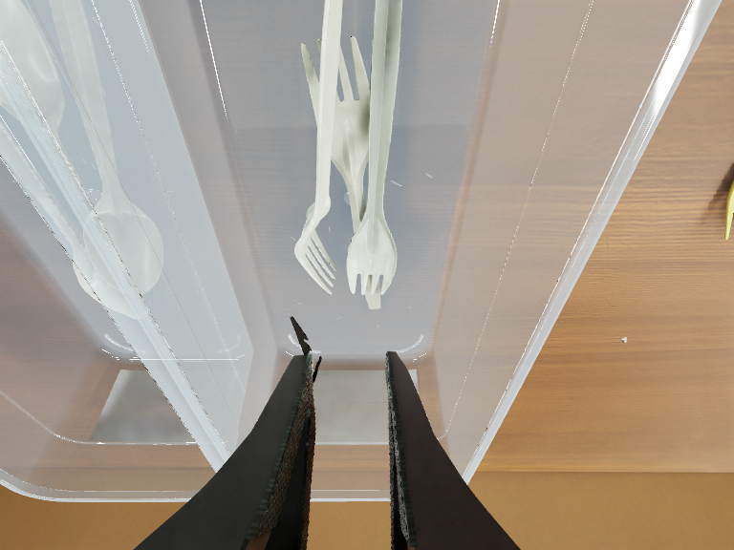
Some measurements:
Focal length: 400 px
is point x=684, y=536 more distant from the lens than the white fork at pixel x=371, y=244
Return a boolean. True
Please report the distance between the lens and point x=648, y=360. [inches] 12.4 in
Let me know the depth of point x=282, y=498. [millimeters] 77 mm
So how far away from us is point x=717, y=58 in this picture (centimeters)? 16.4 cm
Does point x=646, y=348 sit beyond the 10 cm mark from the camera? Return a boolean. True
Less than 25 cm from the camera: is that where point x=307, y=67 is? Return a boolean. True
